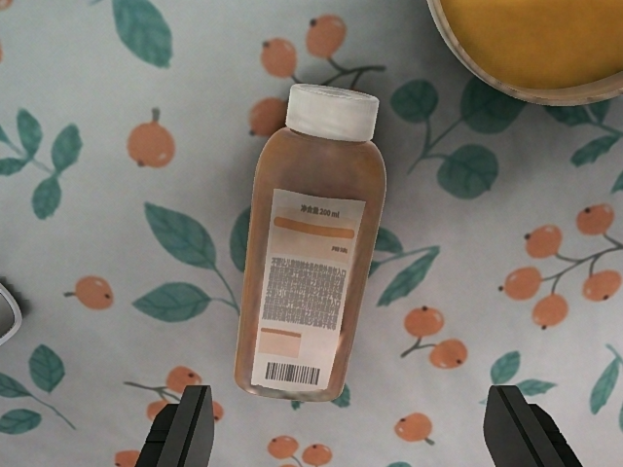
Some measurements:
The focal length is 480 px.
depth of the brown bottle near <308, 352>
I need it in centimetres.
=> 25.1 cm.
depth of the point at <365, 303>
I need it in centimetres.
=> 28.5 cm.
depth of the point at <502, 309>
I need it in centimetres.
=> 28.7 cm.
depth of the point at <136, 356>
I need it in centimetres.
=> 30.0 cm.
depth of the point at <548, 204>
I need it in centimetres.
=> 26.2 cm.
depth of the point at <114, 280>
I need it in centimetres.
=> 27.9 cm.
